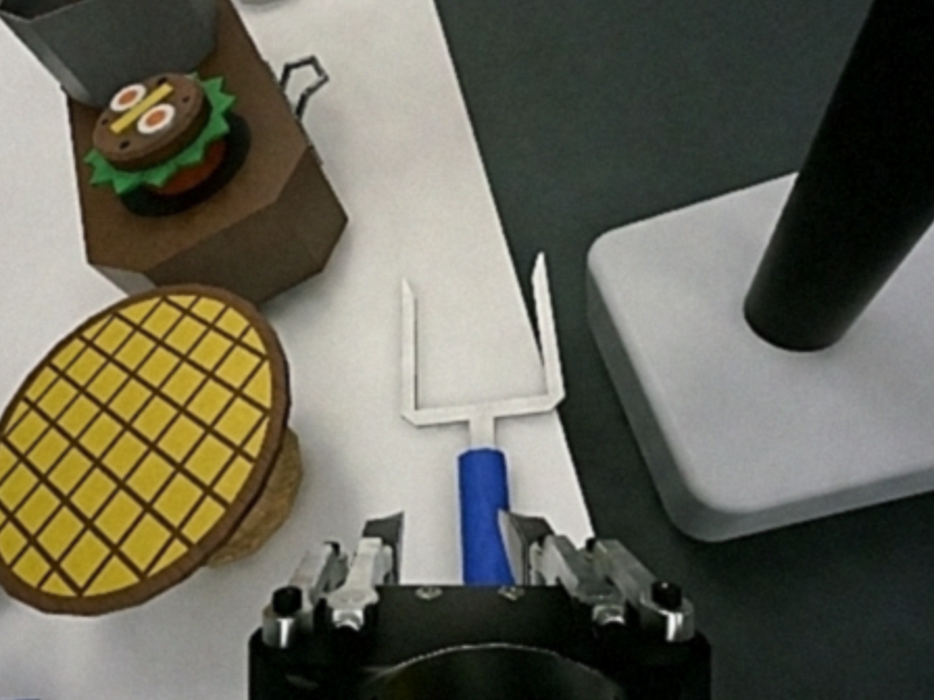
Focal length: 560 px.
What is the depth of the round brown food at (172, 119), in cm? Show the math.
True span ≈ 9.5 cm
Edges: (93, 166), (223, 91)
Span in pixels = √((223 − 93)² + (166 − 91)²) = 150 px
Depth = focal length × true span ÷ span in pixels = 560 × 9.5 ÷ 150 = 35.5 cm
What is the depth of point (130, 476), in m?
0.247
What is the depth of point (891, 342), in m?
0.726
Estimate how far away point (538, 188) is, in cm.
133.6
